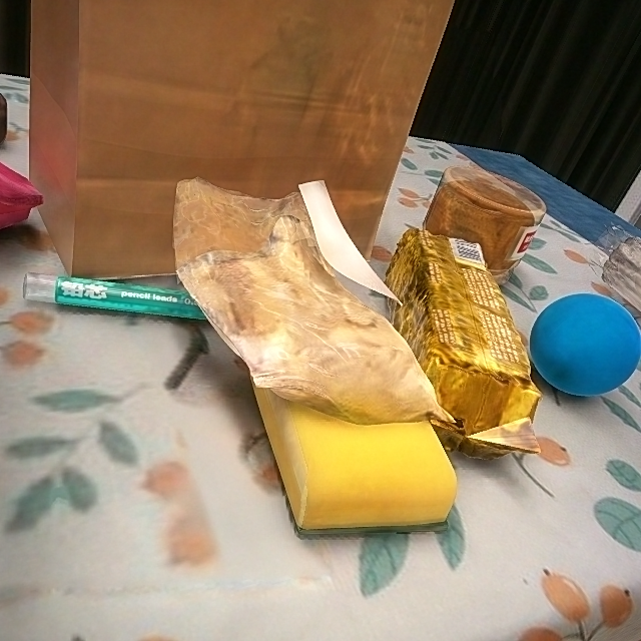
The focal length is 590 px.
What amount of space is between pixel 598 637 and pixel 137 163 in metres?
0.297

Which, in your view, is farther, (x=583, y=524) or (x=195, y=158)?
(x=195, y=158)

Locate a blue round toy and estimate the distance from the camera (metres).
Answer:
[591, 327], 0.336 metres

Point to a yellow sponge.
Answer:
[374, 473]

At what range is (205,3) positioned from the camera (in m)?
0.266

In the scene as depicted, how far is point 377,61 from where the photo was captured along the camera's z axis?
0.330 metres

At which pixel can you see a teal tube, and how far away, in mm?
(54, 291), 294 mm

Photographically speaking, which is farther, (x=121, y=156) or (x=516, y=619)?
(x=121, y=156)

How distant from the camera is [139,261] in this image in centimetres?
33.6

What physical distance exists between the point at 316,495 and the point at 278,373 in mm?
49

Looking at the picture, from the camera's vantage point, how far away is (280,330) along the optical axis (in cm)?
24.7

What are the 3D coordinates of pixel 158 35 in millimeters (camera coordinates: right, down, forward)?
(-73, -128, 265)

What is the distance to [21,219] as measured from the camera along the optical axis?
353 mm

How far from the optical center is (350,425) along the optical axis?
249 mm

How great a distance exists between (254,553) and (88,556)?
58 millimetres

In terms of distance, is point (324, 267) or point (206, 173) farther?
point (206, 173)

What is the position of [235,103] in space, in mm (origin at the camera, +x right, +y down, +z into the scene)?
(-43, -110, 300)

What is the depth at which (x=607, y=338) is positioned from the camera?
0.333 m

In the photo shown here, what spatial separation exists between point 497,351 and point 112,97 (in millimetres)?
220

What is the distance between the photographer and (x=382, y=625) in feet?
0.688

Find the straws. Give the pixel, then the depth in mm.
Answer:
(608,257), 514 mm
